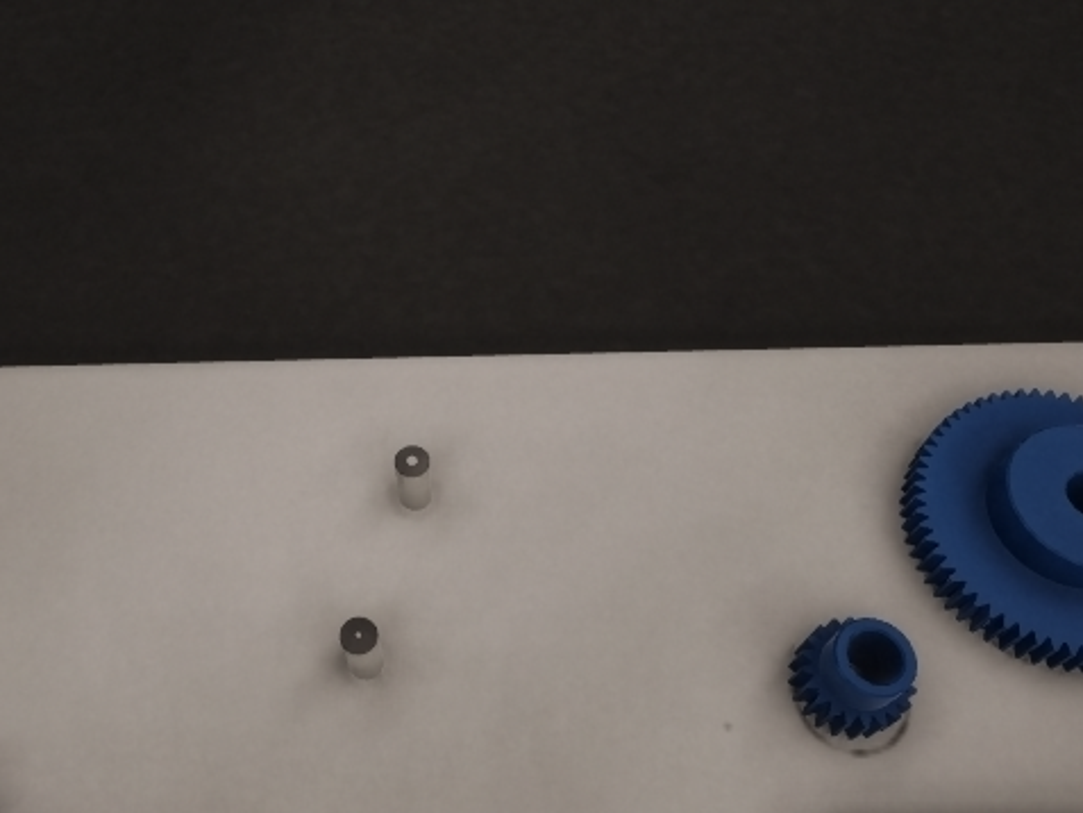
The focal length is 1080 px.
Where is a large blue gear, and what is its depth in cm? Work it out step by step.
Position in the image: (1045, 580)
Edges: (1016, 393), (1016, 658)
Size in the image = 658 - 393 = 265 px
Real size ≈ 5.9 cm
Depth = focal length · real size / size in the image = 1080 · 5.9 / 265 = 24.0 cm
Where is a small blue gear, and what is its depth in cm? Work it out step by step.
Position in the image: (843, 689)
Edges: (790, 679), (914, 679)
Size in the image = 914 - 790 = 124 px
Real size ≈ 2.4 cm
Depth = focal length · real size / size in the image = 1080 · 2.4 / 124 = 20.9 cm
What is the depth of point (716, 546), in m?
0.24
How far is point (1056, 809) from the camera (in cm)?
21.0
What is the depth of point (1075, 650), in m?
0.21
